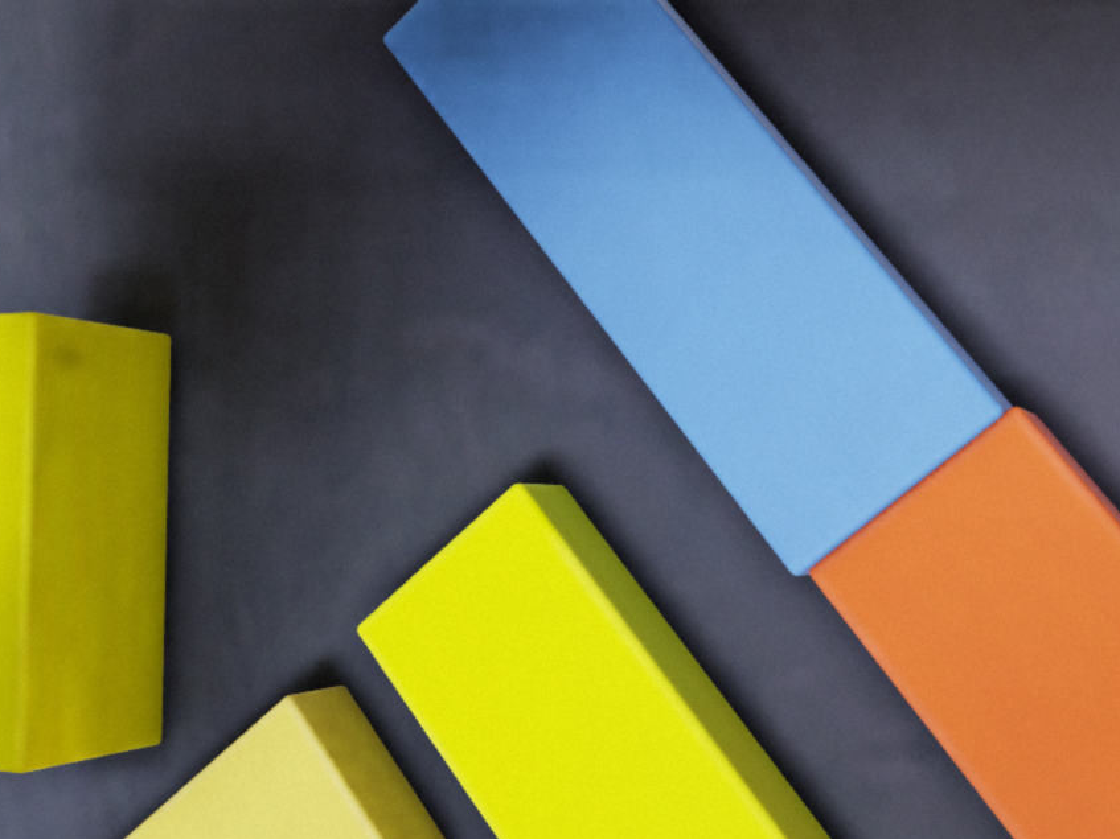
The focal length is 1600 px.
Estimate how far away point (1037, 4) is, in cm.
18.0
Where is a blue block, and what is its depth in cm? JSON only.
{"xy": [760, 379], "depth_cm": 17.5}
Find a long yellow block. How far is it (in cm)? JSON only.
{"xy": [611, 691], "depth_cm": 18.1}
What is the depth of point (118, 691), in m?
0.214
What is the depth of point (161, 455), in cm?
22.3
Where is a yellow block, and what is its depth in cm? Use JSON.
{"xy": [87, 474], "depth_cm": 20.9}
